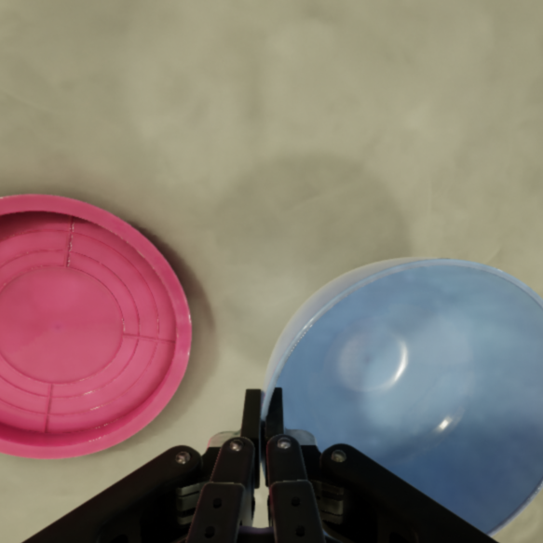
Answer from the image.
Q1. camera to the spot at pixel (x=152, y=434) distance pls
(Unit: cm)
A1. The spot at pixel (x=152, y=434) sits about 29.0 cm away.

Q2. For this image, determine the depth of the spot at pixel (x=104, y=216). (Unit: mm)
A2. About 235 mm.

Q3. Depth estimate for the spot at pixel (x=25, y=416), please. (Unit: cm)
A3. The spot at pixel (x=25, y=416) sits about 27.0 cm away.

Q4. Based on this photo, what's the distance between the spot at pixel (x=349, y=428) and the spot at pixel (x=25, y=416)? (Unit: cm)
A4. Around 22.0 cm.

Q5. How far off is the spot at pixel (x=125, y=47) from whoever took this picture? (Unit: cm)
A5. It's about 23.2 cm away.

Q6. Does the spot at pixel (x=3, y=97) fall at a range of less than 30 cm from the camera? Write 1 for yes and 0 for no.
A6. 1

